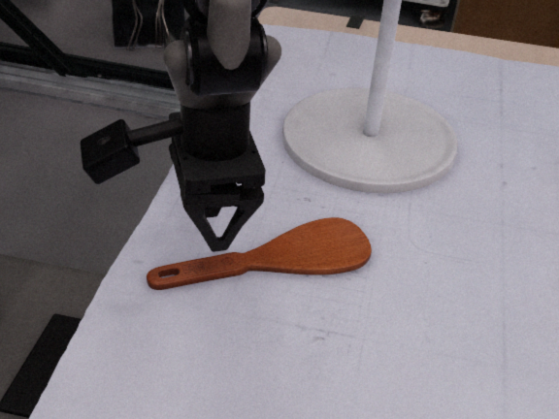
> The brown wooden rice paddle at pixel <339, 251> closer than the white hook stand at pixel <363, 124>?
yes
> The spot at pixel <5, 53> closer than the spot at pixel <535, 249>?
no
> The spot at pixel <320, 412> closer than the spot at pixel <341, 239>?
yes
